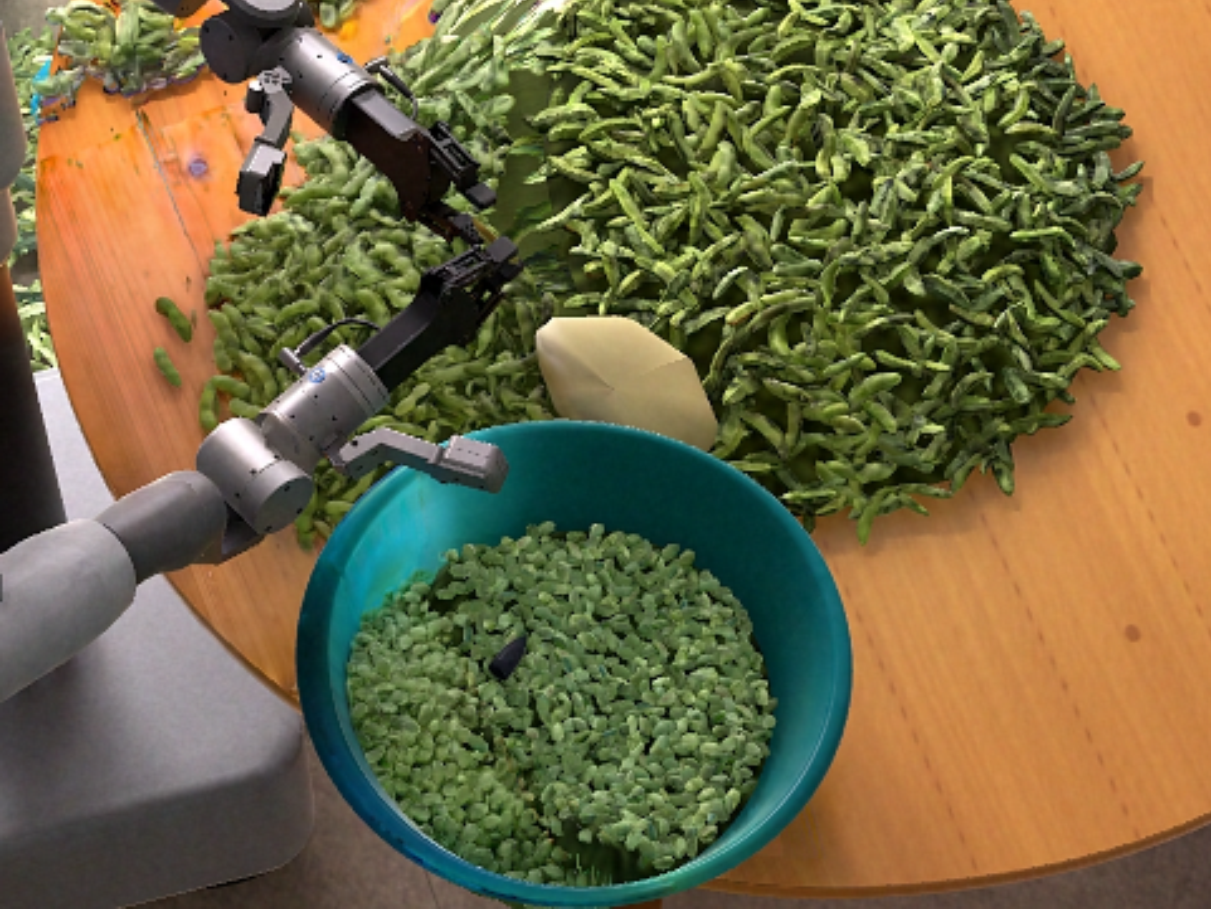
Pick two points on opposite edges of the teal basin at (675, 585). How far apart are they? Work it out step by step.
Physical span ≈ 41.8 cm
Edges: (295, 664), (853, 664)
Span in pixels = 853 - 295 = 558 px
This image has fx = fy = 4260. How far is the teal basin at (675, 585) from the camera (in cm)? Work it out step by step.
Distance from the camera = focal length · physical span / span in pixels = 4260 · 41.8 / 558 = 319.1 cm
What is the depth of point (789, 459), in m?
3.41
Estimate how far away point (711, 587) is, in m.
3.32
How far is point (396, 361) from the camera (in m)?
3.23
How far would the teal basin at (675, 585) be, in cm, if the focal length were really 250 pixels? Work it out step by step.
Distance from the camera = focal length · physical span / span in pixels = 250 · 41.8 / 558 = 18.7 cm
